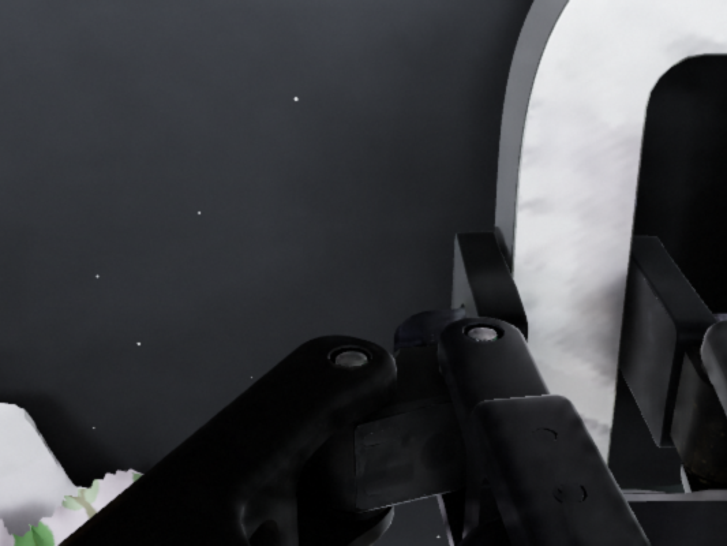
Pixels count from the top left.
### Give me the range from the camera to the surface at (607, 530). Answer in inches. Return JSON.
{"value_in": 3.2}

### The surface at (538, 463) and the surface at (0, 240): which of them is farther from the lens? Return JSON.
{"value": "surface at (0, 240)"}

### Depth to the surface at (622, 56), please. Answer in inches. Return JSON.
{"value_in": 5.5}

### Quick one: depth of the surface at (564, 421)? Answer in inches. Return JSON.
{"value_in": 3.9}

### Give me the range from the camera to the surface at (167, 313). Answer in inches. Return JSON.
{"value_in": 8.3}

